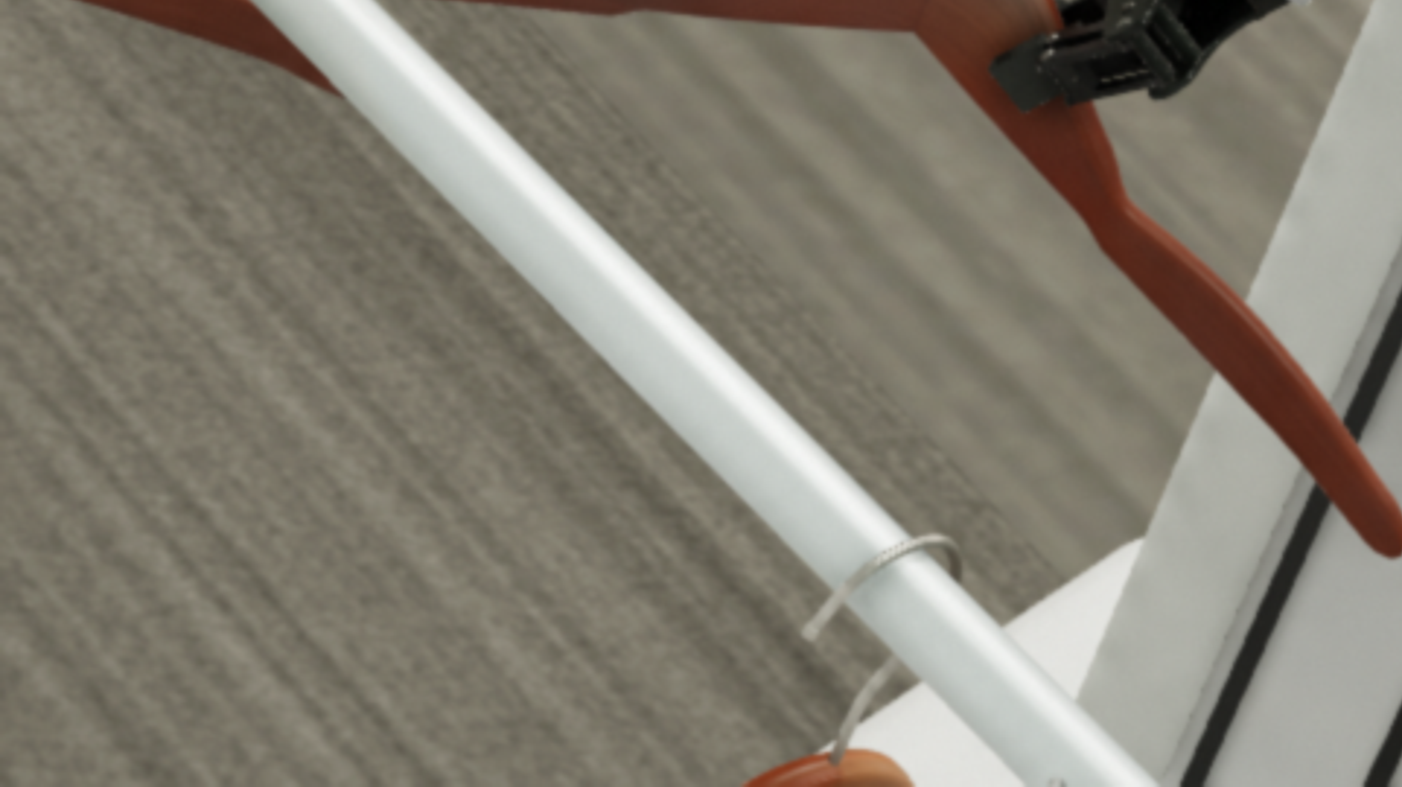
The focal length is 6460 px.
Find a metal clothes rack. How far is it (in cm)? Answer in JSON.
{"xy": [543, 252], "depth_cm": 184.4}
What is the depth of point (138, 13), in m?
2.148
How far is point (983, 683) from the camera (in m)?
1.760
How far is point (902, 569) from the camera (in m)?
1.779
